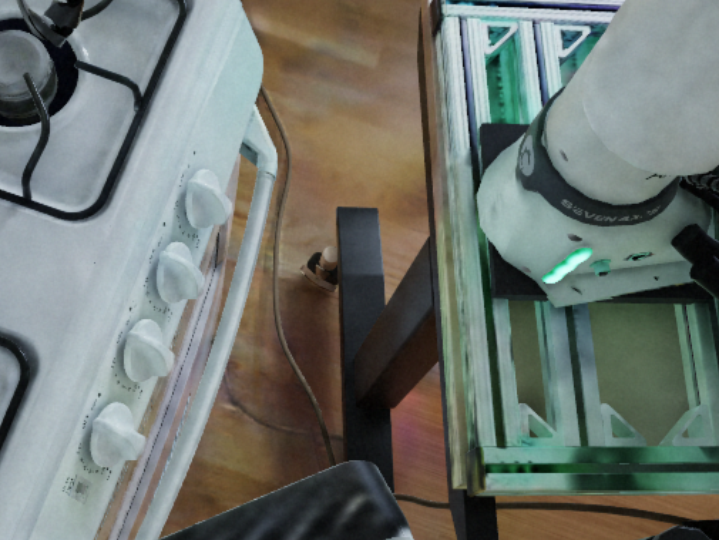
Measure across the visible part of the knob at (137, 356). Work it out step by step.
Physical size ≈ 3.4 cm
Opposite edges: (124, 364), (162, 343)
Apparent size = √((162 - 124)² + (364 - 343)²) = 43 px
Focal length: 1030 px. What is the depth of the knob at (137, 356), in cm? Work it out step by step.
Depth = focal length · physical size / apparent size = 1030 · 3.4 / 43 = 81.4 cm
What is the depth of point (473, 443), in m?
0.90
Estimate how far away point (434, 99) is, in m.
1.03
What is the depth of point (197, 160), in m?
0.87
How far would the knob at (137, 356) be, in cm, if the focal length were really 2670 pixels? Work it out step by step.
Depth = focal length · physical size / apparent size = 2670 · 3.4 / 43 = 211.1 cm
